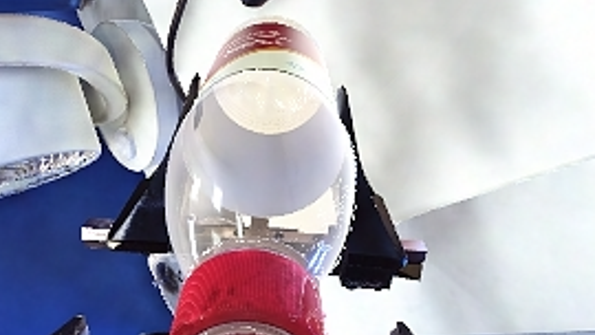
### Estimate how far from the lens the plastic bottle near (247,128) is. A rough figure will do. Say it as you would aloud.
five inches

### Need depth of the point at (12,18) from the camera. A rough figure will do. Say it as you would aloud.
eighteen inches

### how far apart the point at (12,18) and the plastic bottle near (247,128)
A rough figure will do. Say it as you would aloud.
eighteen inches

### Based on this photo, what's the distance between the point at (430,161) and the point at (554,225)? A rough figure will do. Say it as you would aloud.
four inches

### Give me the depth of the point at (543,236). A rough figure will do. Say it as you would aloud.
thirteen inches

